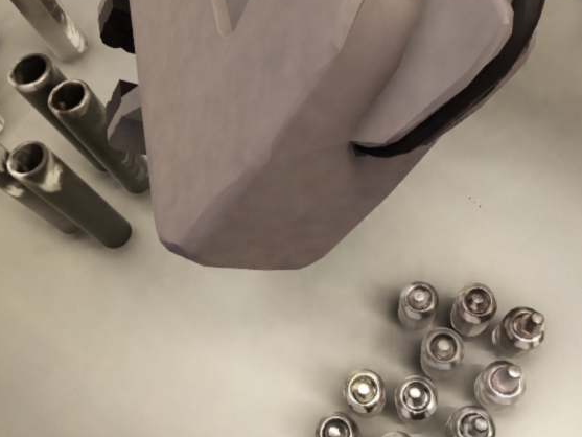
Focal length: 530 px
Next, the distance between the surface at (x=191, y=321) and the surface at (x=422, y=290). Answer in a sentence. In the real scene, the surface at (x=191, y=321) and the surface at (x=422, y=290) are separated by 9.3 cm, point to point.
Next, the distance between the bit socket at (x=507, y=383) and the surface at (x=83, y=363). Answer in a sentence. In the real scene, the bit socket at (x=507, y=383) and the surface at (x=83, y=363) are separated by 16.0 cm, point to point.
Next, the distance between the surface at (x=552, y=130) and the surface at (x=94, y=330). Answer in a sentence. In the real scene, the surface at (x=552, y=130) and the surface at (x=94, y=330) are separated by 21.2 cm, point to point.
